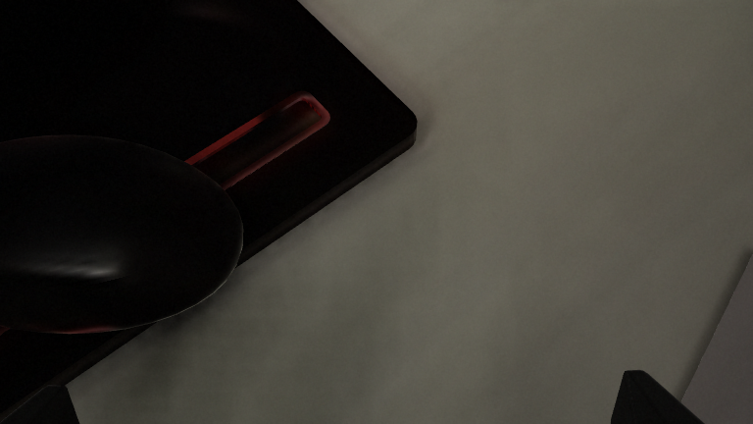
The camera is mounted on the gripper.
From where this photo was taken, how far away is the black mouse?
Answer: Looks like 200 mm.
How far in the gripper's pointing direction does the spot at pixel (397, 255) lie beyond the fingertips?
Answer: Still 102 mm.
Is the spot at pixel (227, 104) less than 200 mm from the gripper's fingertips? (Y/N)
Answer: Y
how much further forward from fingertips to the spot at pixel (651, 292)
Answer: Around 90 mm to go.
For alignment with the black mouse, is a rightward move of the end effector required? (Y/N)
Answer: N
